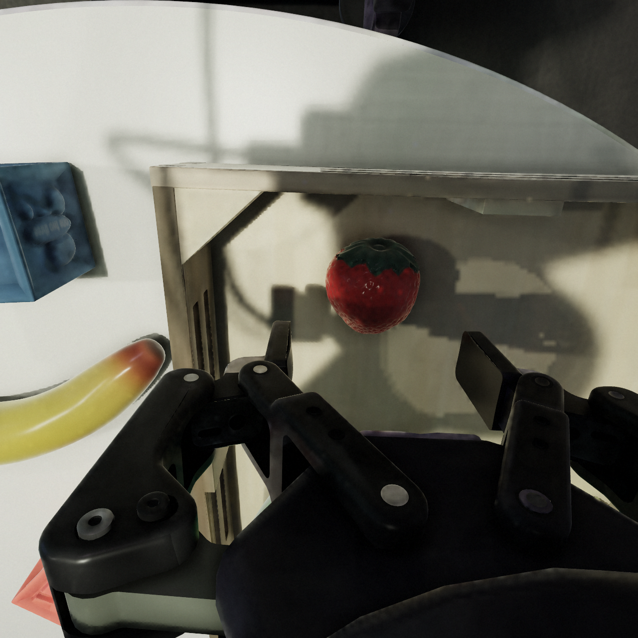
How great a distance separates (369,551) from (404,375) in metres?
0.181

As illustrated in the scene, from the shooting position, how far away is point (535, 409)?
9.8cm

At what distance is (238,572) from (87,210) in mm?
205

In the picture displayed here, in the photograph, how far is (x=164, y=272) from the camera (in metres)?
0.169

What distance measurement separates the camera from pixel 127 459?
8.1cm

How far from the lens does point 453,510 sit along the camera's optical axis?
0.254 feet

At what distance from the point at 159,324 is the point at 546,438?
0.674 feet

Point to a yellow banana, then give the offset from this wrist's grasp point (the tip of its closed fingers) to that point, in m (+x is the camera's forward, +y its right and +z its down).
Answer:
[46, 422], offset (0.049, -0.169, 0.048)

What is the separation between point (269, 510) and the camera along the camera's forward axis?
76 mm

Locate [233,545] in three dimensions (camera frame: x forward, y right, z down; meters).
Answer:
(0.070, -0.015, 0.039)

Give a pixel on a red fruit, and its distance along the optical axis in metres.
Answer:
[377, 281], 0.180 metres

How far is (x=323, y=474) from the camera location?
3.14 inches

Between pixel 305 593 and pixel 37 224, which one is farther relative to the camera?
pixel 37 224

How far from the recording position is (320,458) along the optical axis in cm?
8.0

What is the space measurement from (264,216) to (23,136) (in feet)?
0.398

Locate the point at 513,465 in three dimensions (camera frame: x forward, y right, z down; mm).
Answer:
(81, 38, 29)

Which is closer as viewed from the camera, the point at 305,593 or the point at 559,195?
the point at 305,593

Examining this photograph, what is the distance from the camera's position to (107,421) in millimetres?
230

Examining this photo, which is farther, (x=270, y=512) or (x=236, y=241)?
(x=236, y=241)
